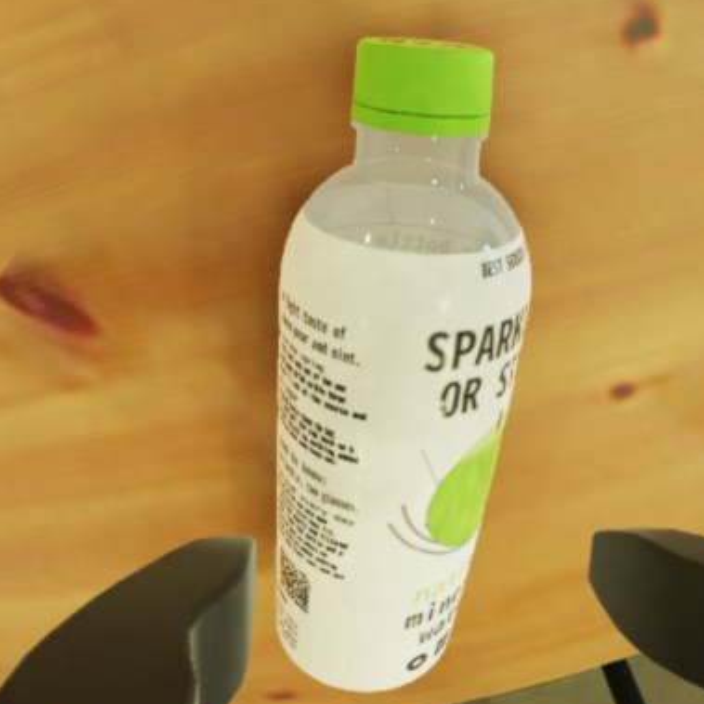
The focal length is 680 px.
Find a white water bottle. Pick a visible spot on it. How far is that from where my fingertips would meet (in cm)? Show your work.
Where the fingertips would meet: pixel (434, 573), depth: about 14.3 cm
White water bottle: pixel (363, 524), depth: about 15.9 cm
Ahead = object depth - fingertip depth = 15.9 - 14.3 = 1.6 cm
Right of the fingertips: about -1.5 cm
Down from the fingertips: about -0.7 cm
Total distance = sqrt(ahead^2 + right^2 + down^2) = sqrt(1.6^2 + (-1.5)^2 + (-0.7)^2) = 2.3 cm
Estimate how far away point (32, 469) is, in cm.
22.8
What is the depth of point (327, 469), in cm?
15.8
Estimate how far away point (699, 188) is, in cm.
18.6
